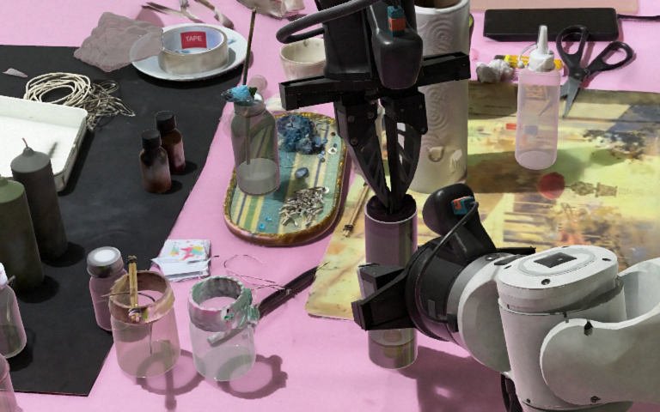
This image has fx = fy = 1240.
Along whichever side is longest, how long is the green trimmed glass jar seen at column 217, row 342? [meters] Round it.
~0.1 m
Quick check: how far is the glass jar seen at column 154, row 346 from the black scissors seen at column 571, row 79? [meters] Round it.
~0.6 m
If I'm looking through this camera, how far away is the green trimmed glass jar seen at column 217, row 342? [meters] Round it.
~1.0 m
